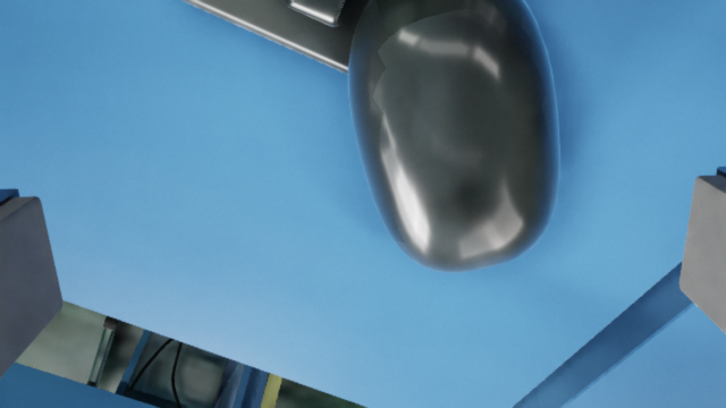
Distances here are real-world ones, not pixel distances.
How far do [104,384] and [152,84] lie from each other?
167.9 centimetres

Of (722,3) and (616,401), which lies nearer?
(722,3)

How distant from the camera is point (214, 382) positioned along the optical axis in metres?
1.321

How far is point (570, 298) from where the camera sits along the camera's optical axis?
0.846 ft

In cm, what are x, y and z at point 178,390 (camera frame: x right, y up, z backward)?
(-37.0, -37.4, -127.6)

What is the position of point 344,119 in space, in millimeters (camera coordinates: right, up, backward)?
(-6, 28, -214)

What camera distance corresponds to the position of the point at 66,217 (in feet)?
0.836

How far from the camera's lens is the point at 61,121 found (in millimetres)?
225

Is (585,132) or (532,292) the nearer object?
(585,132)

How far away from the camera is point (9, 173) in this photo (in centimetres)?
24.3

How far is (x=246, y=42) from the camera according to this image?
0.655 ft

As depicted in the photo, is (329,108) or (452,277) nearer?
(329,108)

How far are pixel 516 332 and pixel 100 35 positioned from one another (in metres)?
0.199

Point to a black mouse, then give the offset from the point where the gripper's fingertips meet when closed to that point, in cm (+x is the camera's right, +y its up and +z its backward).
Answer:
(483, 69), offset (2.8, 3.8, -6.2)

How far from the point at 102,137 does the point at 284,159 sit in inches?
2.59

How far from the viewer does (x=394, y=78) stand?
0.155m

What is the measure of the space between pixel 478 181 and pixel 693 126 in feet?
0.278

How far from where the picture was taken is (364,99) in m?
0.164
